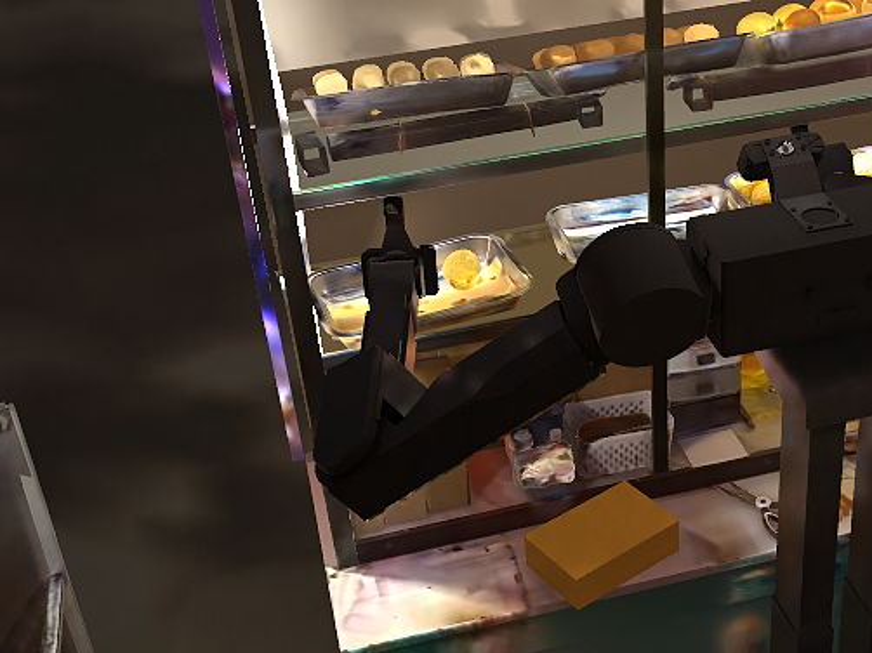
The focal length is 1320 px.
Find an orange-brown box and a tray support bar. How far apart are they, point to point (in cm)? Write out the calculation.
Orange-brown box: at (593, 551), depth: about 190.2 cm
Tray support bar: at (454, 125), depth: about 175.6 cm
Gap in the image plane: about 61.9 cm
Depth gap = 190.2 - 175.6 = 14.6 cm
Total distance = sqrt(gap in the image plane^2 + depth gap^2) = sqrt(61.9^2 + 14.6^2) = 63.6 cm
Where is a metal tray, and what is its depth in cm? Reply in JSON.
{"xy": [860, 35], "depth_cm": 183.3}
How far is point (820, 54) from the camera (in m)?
1.82
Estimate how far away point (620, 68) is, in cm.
177.4
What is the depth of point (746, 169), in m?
1.46
